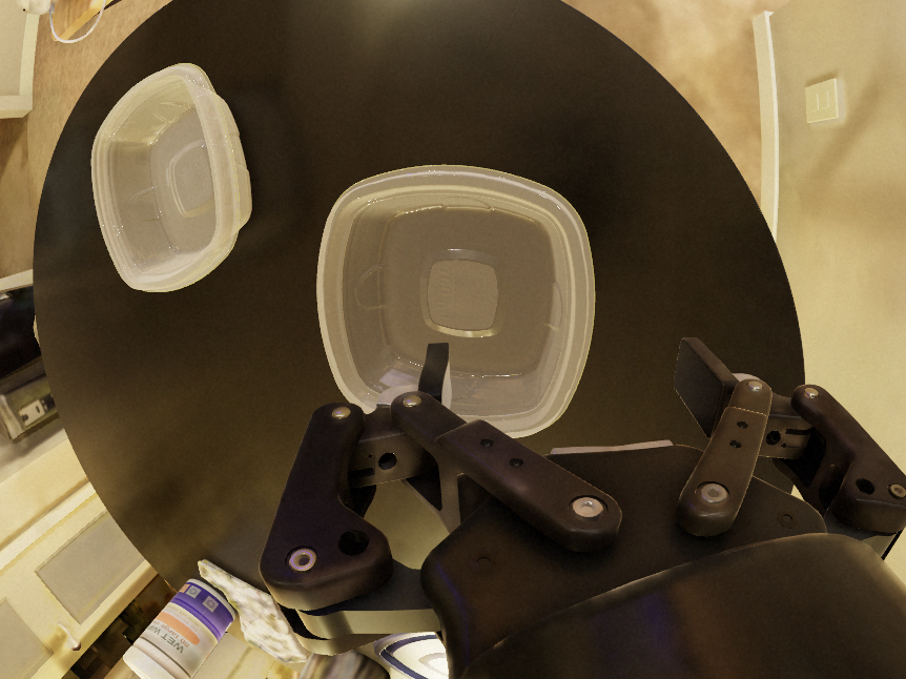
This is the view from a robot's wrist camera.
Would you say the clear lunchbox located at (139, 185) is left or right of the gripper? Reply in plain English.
To line up with the clear lunchbox located at (139, 185), the gripper must shift left.
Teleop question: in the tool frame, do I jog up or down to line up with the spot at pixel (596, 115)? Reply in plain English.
In gripper coordinates, the vertical direction toward the spot at pixel (596, 115) is up.
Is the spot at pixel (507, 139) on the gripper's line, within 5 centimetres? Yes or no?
no
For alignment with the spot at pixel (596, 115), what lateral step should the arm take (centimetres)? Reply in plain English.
I need to move sideways to line up with the spot at pixel (596, 115), and the move is 4.5 centimetres to the right.
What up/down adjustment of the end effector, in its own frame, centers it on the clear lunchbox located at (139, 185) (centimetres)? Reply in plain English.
The up/down offset of the clear lunchbox located at (139, 185) from the tool axis, in the gripper's frame, is 7.3 centimetres up.
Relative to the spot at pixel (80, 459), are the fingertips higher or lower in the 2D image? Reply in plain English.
In the 2D image, the fingertips appear higher than the spot at pixel (80, 459).
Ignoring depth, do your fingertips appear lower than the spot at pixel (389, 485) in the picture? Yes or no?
No.
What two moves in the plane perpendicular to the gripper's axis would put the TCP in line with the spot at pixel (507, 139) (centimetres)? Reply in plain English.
In the tool frame, pointing the fingers straight at the spot at pixel (507, 139) calls for a shift of 1.4 centimetres to the left and 8.4 centimetres up.
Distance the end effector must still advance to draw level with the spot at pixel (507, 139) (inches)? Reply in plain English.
The along-axis distance from the fingertips to the spot at pixel (507, 139) works out to 5.8 inches.
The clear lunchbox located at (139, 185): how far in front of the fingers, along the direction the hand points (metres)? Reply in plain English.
To be level with the clear lunchbox located at (139, 185), the gripper must still advance 0.191 metres.
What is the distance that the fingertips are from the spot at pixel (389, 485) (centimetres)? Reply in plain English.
The spot at pixel (389, 485) is located 28.4 centimetres from the end effector's fingertips.
